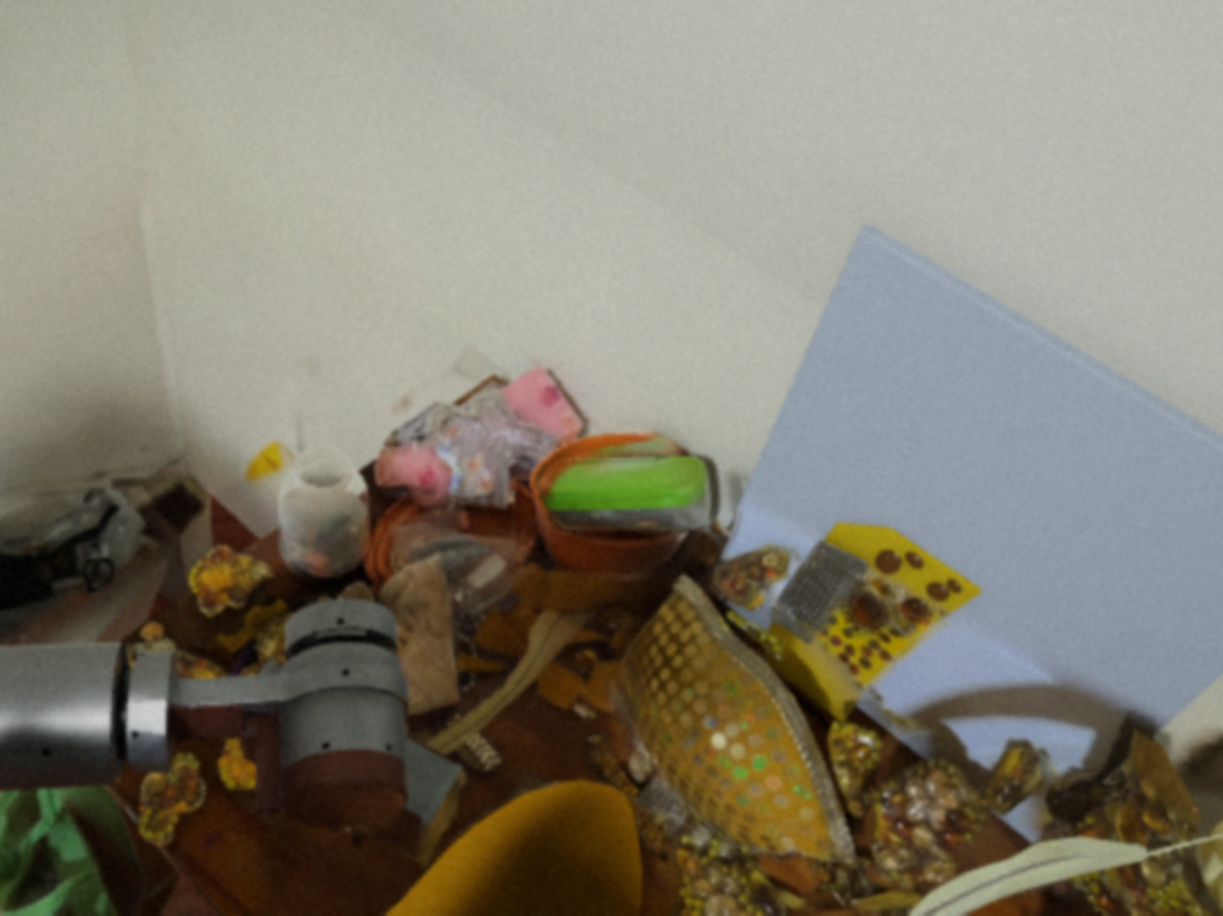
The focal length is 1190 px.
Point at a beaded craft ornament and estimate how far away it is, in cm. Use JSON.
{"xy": [1102, 843], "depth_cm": 62.4}
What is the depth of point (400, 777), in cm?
61.1
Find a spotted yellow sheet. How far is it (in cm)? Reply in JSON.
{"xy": [867, 600], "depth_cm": 95.4}
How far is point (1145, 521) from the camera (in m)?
0.759
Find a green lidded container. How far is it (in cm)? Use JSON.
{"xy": [618, 488], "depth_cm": 103.1}
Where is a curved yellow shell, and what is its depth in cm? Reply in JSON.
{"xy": [683, 658], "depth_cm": 91.6}
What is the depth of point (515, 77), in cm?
103.0
